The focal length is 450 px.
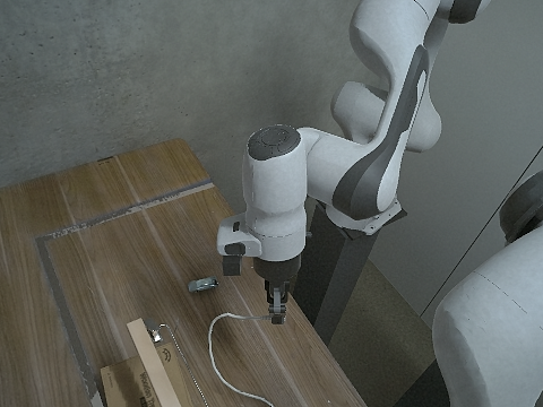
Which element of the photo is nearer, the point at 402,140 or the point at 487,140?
the point at 402,140

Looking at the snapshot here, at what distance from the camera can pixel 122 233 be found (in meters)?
1.15

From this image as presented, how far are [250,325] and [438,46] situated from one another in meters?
0.71

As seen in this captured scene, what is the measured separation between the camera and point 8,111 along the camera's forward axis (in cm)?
108.6

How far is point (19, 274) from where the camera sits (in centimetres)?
104.5

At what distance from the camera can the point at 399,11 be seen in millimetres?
629

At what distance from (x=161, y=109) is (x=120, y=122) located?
12.4 cm

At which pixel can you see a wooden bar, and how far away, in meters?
[164,388], 0.709 meters

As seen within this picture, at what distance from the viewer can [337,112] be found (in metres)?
1.03

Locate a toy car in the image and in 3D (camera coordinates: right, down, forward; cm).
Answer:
(201, 286), at (-16.5, 19.6, 105.8)

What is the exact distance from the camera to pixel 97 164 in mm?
1311

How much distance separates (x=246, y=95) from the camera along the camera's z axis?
1460 mm

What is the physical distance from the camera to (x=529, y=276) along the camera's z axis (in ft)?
1.31

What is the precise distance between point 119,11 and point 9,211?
0.58 m

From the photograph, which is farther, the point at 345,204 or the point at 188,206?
the point at 188,206

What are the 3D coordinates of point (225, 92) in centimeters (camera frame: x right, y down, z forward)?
(-14.4, -34.9, 140.5)

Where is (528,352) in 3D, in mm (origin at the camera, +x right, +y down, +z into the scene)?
(220, 127, 387)

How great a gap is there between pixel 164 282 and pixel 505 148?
1.11 meters
